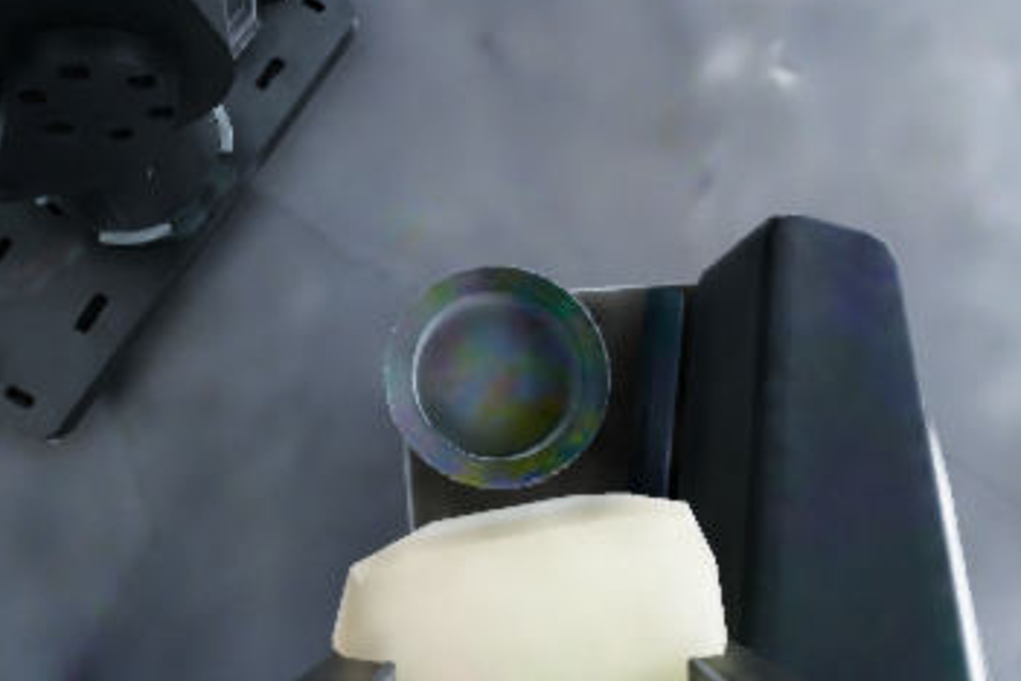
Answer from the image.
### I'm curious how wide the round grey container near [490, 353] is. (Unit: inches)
It measures about 1.6 in.

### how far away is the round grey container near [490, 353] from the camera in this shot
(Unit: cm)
Maybe 15.2 cm.

